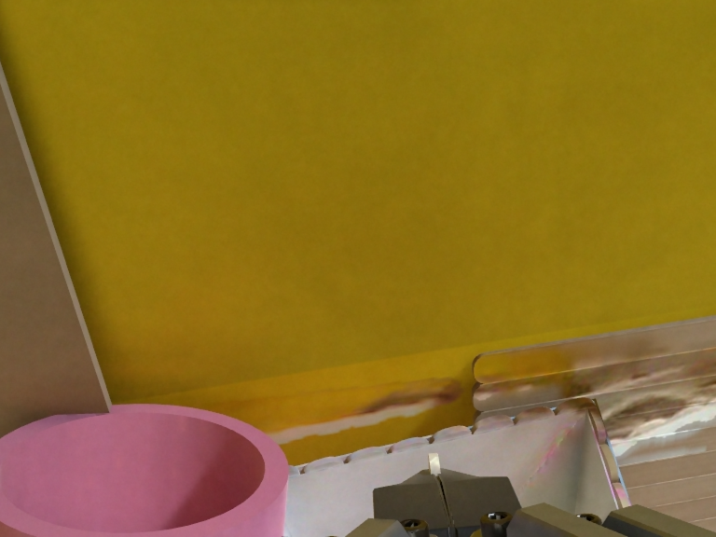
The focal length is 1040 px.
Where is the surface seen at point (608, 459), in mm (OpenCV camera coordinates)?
(62, 48, 258)

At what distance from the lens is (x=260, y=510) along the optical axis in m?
0.203

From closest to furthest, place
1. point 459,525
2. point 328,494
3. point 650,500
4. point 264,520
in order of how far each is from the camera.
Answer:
point 459,525
point 264,520
point 328,494
point 650,500

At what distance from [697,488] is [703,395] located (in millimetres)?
39

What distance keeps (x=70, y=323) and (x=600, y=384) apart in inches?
5.69

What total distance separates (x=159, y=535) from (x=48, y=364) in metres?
0.054

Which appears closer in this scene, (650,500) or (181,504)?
(181,504)

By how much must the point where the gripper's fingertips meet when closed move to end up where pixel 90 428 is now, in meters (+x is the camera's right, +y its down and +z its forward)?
(-0.078, -0.010, 0.008)

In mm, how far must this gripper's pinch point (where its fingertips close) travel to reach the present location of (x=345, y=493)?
40

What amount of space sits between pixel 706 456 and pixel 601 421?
6.2cm

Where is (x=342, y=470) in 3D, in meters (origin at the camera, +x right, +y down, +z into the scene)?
(-0.004, 0.051, 0.260)

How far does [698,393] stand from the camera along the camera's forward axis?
292 millimetres

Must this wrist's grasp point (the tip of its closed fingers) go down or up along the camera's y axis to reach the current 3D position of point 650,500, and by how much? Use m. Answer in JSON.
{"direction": "down", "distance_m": 0.023}

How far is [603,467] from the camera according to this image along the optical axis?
25.8cm

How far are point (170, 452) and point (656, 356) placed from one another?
0.434 ft

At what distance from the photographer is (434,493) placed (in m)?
0.188

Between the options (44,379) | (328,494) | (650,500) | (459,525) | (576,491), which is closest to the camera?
(459,525)

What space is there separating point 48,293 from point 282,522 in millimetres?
67

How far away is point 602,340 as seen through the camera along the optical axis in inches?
10.83

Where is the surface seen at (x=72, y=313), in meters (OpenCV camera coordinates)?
(-0.060, 0.009, 0.216)

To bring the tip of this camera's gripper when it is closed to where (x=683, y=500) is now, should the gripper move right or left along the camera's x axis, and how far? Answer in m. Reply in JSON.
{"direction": "right", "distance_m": 0.083}

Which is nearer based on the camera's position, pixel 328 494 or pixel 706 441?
pixel 328 494

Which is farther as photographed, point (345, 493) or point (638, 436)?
point (638, 436)

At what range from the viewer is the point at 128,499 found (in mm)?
249

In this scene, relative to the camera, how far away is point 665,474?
309 millimetres

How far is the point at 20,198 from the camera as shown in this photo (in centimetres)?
19.3

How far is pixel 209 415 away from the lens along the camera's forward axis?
0.244 m
